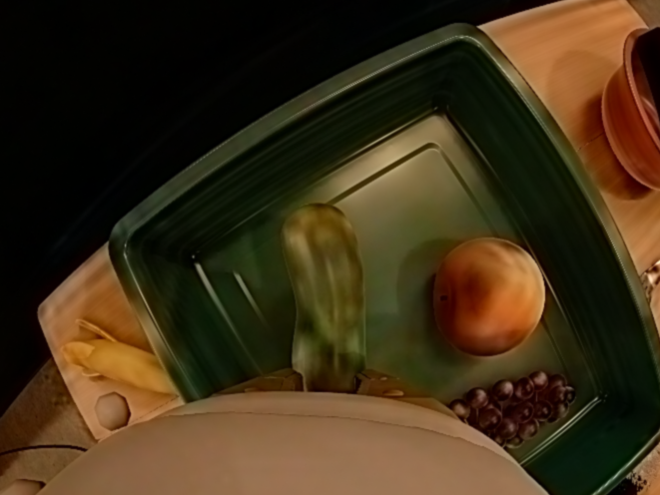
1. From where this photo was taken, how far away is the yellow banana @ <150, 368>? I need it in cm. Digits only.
22.8
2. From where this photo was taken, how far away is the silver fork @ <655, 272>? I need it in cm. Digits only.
22.3
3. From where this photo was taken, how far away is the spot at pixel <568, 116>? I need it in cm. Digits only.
24.7
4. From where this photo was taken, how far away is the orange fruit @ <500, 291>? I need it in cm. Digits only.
16.5
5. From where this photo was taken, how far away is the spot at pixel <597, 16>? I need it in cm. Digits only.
25.4
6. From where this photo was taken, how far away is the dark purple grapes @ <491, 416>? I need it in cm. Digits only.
20.1
